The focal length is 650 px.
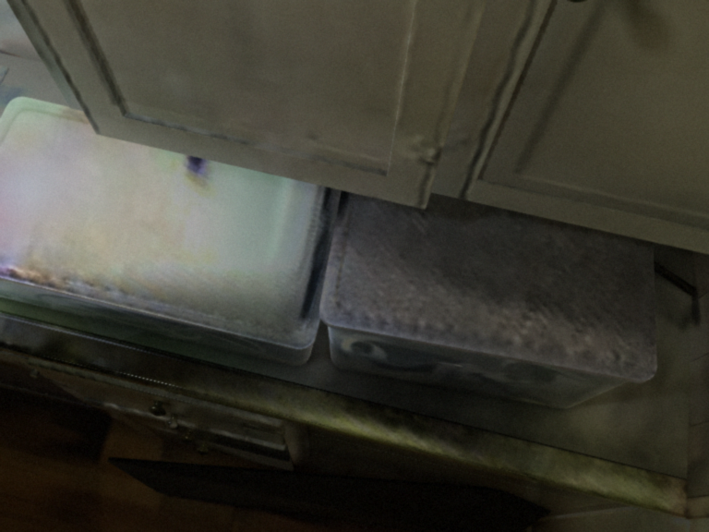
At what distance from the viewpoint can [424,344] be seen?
83.7 centimetres

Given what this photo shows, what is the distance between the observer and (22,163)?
3.295ft

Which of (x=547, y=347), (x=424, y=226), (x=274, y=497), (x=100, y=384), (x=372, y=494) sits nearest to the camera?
(x=547, y=347)

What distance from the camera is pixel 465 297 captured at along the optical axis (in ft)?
2.721

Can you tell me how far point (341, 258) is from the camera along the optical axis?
0.842m

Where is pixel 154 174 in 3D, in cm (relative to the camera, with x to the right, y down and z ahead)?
(-31.2, -14.4, 100.9)

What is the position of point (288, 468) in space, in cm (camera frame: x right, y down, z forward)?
(-18.0, 55.2, 175.9)

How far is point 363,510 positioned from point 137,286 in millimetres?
889

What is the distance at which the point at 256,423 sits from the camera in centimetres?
112.2

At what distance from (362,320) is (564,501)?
0.732 metres

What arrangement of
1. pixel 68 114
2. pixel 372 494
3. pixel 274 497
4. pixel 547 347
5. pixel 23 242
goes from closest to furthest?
1. pixel 547 347
2. pixel 23 242
3. pixel 68 114
4. pixel 372 494
5. pixel 274 497

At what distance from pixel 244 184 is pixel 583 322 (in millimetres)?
540

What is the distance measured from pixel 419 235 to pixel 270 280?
0.792ft

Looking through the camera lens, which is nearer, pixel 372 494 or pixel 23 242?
pixel 23 242

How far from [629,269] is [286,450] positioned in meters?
0.851

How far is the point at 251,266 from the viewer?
0.964 metres

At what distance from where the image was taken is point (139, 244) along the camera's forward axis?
96.7 centimetres

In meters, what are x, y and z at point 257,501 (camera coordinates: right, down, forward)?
(-0.247, 0.596, 1.637)

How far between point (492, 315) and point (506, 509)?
2.667ft

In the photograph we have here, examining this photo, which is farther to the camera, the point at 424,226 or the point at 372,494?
the point at 372,494

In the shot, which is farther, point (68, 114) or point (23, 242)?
point (68, 114)

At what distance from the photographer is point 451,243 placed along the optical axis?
0.859m

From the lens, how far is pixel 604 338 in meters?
0.815
